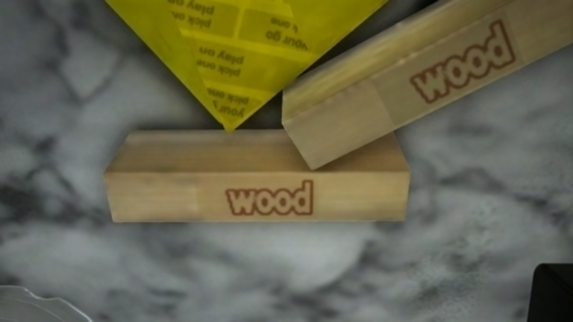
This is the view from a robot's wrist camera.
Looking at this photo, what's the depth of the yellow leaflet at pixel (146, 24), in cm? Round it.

12 cm.

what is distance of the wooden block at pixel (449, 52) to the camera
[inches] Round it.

4 in.

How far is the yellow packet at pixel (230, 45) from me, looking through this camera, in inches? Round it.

5 in.

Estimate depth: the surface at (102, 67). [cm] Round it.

13 cm.

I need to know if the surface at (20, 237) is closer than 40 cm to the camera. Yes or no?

Yes.

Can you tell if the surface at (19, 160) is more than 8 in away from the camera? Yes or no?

No.

